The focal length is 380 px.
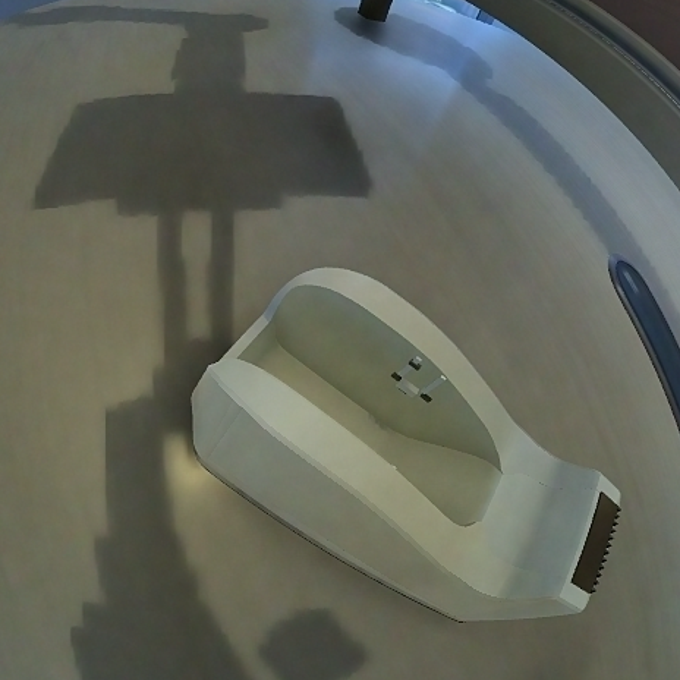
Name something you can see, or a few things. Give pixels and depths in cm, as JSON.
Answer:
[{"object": "white tape dispenser", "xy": [330, 370], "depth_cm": 10.5}, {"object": "dark cable grommet", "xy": [641, 292], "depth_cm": 22.1}]

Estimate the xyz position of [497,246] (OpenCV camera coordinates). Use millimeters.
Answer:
(84, -49, 183)

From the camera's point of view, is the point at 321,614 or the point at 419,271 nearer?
the point at 321,614

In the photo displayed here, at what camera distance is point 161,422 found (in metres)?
0.104

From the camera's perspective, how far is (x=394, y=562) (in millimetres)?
69

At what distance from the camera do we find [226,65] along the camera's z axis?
20.5 cm

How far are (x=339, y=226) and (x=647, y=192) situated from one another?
0.473 meters

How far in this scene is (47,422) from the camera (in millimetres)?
92

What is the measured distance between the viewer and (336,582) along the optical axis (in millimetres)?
98

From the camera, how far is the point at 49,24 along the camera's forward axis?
8.31 inches

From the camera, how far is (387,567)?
2.77 inches

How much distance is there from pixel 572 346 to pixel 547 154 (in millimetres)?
204

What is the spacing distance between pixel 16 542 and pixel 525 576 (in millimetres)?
144

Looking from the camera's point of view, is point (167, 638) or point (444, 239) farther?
point (444, 239)

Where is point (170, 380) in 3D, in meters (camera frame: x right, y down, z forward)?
(-0.054, 0.013, 0.111)

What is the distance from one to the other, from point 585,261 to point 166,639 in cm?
28.6

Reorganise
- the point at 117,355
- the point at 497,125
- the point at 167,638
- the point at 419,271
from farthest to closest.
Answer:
the point at 497,125, the point at 419,271, the point at 117,355, the point at 167,638

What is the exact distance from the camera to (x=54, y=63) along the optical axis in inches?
6.89
